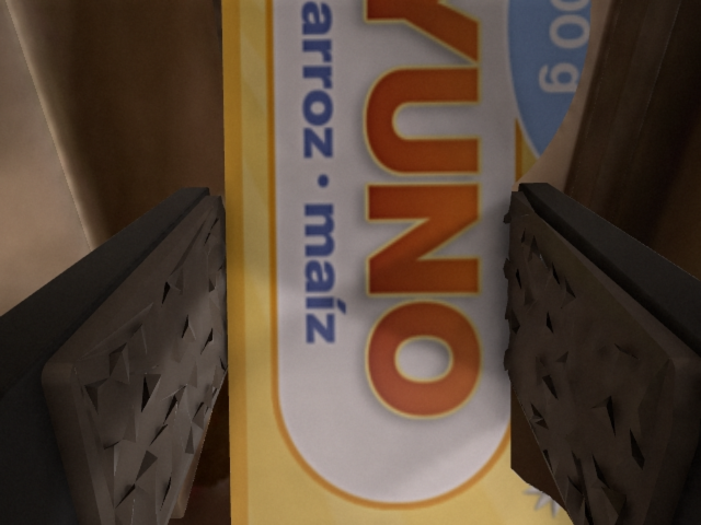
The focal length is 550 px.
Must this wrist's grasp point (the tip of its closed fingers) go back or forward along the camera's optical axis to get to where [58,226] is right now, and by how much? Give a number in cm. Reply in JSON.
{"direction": "forward", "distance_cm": 5.7}

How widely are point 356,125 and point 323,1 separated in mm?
17

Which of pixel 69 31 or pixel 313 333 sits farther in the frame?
pixel 69 31

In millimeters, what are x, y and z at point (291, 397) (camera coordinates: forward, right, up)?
(77, -8, -19)

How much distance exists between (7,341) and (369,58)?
56mm

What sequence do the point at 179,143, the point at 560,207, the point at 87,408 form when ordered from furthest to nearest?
the point at 179,143 → the point at 560,207 → the point at 87,408

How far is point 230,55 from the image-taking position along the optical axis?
75mm

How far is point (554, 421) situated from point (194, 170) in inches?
7.99

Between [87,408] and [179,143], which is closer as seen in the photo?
[87,408]

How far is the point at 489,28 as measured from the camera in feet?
0.245

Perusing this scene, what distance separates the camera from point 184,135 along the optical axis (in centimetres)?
21.9

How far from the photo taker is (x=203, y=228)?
2.65 inches

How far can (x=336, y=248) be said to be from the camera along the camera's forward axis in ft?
0.249

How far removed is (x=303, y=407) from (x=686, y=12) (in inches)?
9.86

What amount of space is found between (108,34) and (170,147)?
54 millimetres

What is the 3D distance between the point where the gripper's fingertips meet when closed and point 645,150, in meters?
0.238

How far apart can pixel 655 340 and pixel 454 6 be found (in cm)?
5.5

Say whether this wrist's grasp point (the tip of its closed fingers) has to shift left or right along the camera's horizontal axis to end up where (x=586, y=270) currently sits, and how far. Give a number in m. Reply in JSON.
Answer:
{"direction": "right", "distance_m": 0.020}

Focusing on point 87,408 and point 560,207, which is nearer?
point 87,408

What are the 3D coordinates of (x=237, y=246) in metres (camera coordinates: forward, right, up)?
(0.076, -0.016, 0.002)

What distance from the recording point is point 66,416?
0.038 m

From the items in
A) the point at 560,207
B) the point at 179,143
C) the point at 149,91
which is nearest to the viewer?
the point at 560,207

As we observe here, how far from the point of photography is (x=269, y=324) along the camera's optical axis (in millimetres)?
76

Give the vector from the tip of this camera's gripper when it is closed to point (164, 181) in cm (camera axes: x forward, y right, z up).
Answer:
(11.5, -6.9, 3.1)

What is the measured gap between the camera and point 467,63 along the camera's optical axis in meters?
0.075

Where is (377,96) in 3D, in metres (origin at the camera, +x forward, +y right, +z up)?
(0.075, 0.004, 0.023)

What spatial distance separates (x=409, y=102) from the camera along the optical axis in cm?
7.5
